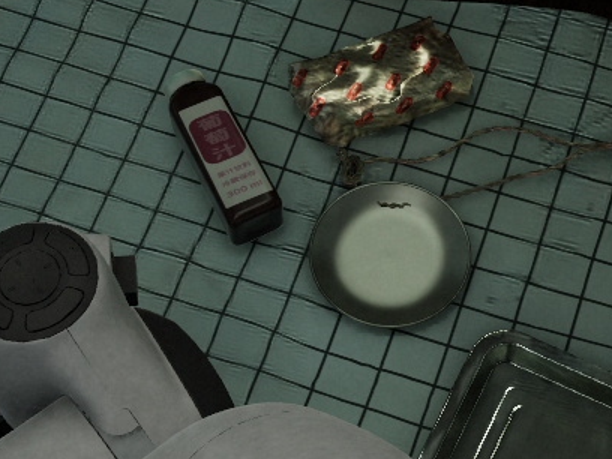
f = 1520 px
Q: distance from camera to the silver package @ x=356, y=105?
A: 1.30 m
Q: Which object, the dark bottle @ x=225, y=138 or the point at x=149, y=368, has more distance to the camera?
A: The dark bottle @ x=225, y=138
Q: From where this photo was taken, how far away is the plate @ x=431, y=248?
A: 1.28 m
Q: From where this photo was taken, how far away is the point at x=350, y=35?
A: 1.37 m
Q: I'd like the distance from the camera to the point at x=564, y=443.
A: 1.20 m
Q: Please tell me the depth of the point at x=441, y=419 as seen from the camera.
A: 1.19 m
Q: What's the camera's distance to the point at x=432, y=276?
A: 1.26 m
